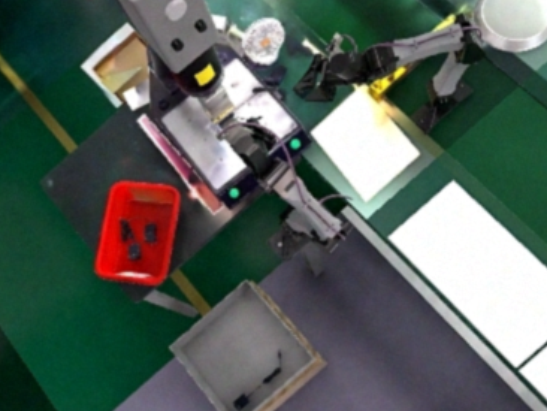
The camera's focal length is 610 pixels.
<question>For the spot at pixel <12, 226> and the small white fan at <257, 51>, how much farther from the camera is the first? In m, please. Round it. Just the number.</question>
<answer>0.9</answer>
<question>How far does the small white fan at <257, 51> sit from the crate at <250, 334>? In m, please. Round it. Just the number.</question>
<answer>1.0</answer>
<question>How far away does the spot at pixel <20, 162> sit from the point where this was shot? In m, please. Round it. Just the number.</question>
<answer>3.1</answer>
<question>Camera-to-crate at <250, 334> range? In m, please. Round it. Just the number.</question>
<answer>2.3</answer>
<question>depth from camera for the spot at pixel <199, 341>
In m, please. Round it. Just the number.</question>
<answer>2.3</answer>
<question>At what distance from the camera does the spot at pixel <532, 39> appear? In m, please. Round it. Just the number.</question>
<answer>2.1</answer>
